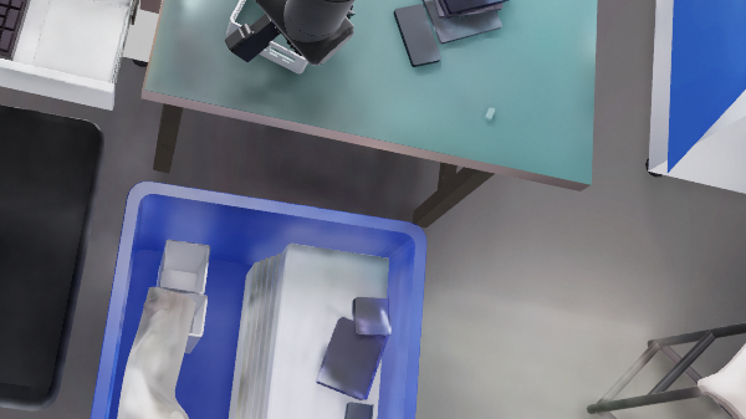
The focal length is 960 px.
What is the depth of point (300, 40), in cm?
121.0
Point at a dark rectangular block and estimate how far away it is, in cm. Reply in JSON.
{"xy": [340, 372], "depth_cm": 158.0}
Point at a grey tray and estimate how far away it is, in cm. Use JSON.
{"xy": [484, 23], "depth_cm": 164.6}
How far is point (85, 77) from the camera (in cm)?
151.7
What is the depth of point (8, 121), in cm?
195.4
